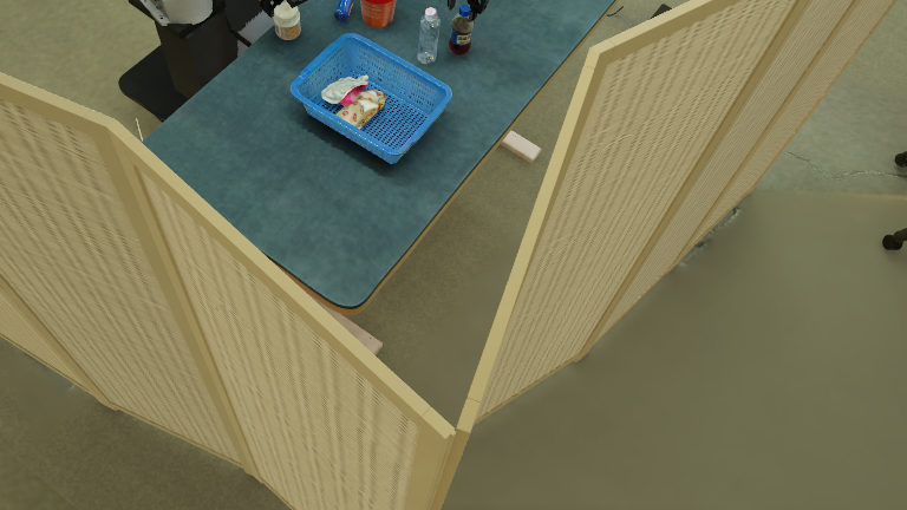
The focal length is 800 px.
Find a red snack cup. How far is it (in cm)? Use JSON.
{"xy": [377, 17], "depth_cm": 223.9}
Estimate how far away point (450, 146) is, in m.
2.11
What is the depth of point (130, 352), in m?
1.77
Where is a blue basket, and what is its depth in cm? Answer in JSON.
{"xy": [354, 44], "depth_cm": 213.5}
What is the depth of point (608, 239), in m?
1.76
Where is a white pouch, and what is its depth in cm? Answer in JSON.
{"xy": [333, 95], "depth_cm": 209.7}
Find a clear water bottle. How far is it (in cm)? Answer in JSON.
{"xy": [424, 48], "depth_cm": 218.2}
